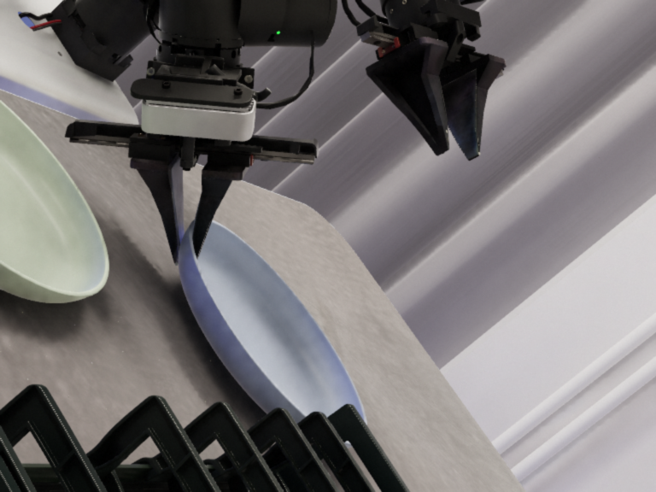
> Give me the range from the camera to the spot at (x=438, y=415).
Depth: 1365 mm.
> I need the actual distance from the spot at (x=438, y=415) to the spot at (x=79, y=159), not the on-screen one.
Just about 456 mm.
> how far is the spot at (x=14, y=444) from the spot at (x=416, y=435) in real life
Approximately 680 mm.
> How far is the spot at (x=14, y=444) from me, looking through this camera?
Looks like 626 mm.
> how about the spot at (x=416, y=435), is it farther than 3000 mm from the camera
Reply YES or NO.
NO
> How far from the camera would you say the spot at (x=384, y=439) is?
The spot at (x=384, y=439) sits about 1194 mm away.
> Looking at this photo, what's the depth of the spot at (x=61, y=446)?
About 615 mm from the camera.
> Is the spot at (x=612, y=390) farther from the camera than the spot at (x=79, y=159), or is it the other way around?
The spot at (x=612, y=390) is further.
